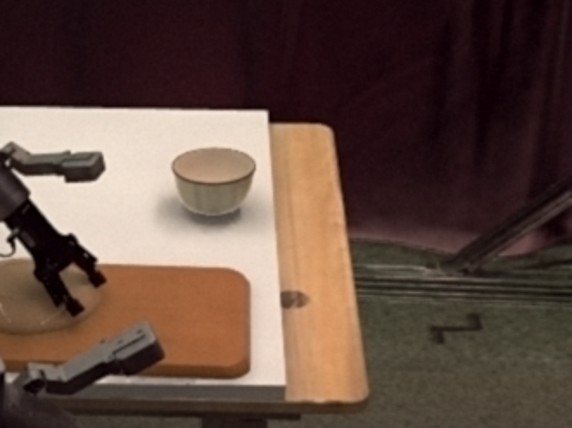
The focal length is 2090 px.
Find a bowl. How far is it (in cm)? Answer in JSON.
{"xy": [216, 183], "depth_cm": 281.3}
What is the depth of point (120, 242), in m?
2.81
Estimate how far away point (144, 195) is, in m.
2.93
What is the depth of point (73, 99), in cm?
417.4
